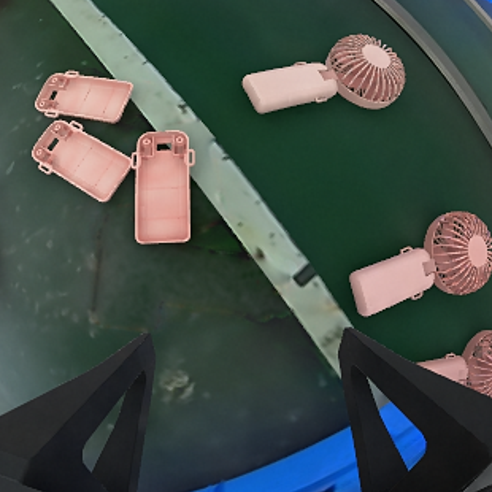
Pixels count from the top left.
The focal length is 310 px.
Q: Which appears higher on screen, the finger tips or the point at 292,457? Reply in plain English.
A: In the camera image, the finger tips appear higher than the point at 292,457.
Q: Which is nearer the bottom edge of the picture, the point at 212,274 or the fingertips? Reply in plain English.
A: The fingertips are nearer the bottom of the picture than the point at 212,274.
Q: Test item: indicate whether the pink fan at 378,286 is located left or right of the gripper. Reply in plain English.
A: Right, I think.
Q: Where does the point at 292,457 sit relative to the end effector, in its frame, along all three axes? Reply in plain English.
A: 5 cm right, 18 cm down and 4 cm forward in the gripper frame.
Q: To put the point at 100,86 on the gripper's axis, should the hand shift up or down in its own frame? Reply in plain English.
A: In the end effector's frame, the vertical direction toward the point at 100,86 is up.
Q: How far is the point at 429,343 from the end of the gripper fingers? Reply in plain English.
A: 27 cm in a straight line.
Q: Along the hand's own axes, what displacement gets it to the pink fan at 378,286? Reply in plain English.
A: The TCP reaches the pink fan at 378,286 after a tool-frame translation of 12 cm right, 5 cm down and 13 cm forward.
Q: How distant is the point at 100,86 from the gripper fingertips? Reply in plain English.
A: That's about 26 cm.
